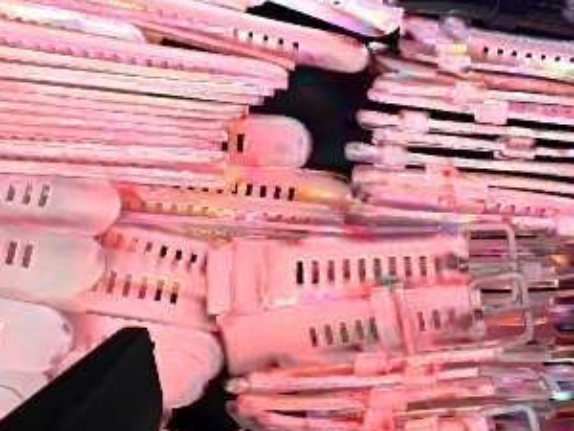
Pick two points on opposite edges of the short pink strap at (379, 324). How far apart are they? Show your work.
Actual size ≈ 9.5 cm
Opposite edges: (222, 346), (529, 305)
Apparent size = √((529 − 222)² + (346 − 305)²) = 310 px
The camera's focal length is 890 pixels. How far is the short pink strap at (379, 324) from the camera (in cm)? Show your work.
Distance from the camera = focal length × actual size ÷ apparent size = 890 × 9.5 ÷ 310 = 27.3 cm
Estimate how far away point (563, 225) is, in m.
0.285
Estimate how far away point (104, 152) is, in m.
0.264
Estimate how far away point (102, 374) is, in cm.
9.5
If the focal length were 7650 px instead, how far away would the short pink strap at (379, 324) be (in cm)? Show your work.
Distance from the camera = focal length × actual size ÷ apparent size = 7650 × 9.5 ÷ 310 = 234.4 cm
